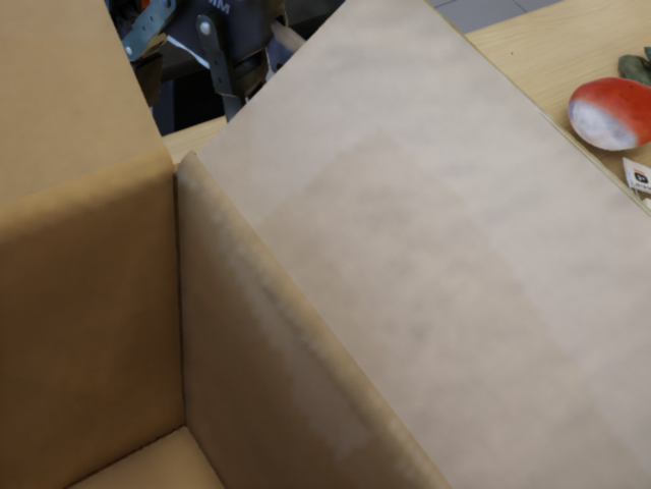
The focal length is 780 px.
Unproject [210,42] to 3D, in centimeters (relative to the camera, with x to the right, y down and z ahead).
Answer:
(-5.6, -9.9, 38.0)

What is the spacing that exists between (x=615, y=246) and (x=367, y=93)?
3.67 inches

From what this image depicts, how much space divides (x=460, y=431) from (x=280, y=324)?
74mm

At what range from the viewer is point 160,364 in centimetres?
41.0

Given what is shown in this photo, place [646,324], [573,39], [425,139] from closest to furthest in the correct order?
[646,324] < [425,139] < [573,39]

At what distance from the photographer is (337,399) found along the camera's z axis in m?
0.256

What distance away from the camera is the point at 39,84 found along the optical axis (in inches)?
10.55

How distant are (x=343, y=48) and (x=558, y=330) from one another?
0.385 ft

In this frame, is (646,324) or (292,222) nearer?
(646,324)

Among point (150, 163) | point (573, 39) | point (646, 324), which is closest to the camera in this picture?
point (646, 324)

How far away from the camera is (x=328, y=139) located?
26.3 centimetres

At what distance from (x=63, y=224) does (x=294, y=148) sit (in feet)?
0.284

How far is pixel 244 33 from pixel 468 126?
16.8cm

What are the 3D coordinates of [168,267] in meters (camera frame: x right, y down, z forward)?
(-0.068, 0.010, 0.339)

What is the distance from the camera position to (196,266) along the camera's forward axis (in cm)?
32.2

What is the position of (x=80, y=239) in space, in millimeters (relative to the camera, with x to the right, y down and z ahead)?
(-91, -2, 289)

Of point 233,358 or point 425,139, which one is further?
point 233,358

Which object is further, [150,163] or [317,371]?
[150,163]

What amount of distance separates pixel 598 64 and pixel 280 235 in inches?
23.71

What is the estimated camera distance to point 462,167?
242 millimetres

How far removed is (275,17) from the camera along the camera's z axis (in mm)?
372

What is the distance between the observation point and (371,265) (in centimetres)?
24.9

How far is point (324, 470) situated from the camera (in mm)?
300
